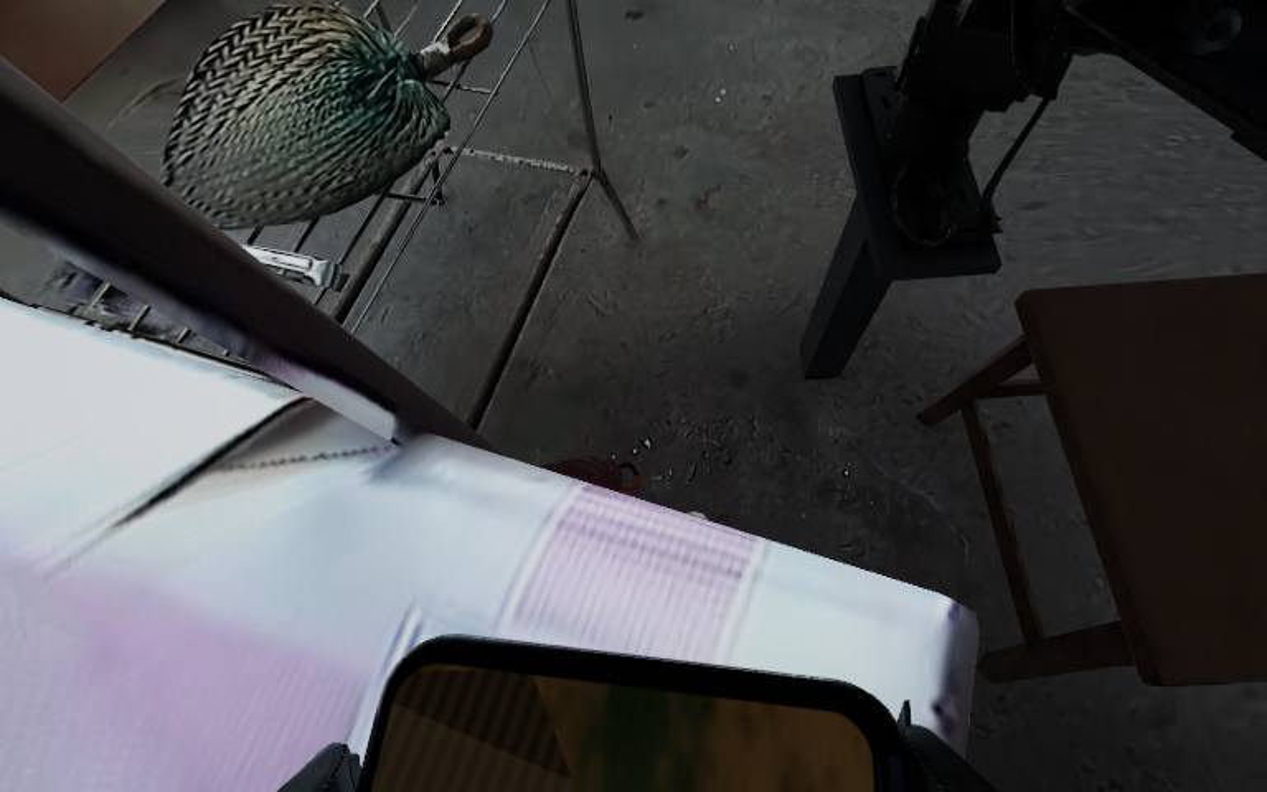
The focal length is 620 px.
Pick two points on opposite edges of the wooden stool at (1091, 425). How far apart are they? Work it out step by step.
Physical span ≈ 34.5 cm
Opposite edges: (1091, 285), (1091, 669)
Span in the image = 669 − 285 = 384 px
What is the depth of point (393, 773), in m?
0.080
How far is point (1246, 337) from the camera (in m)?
0.545
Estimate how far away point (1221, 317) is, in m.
0.554
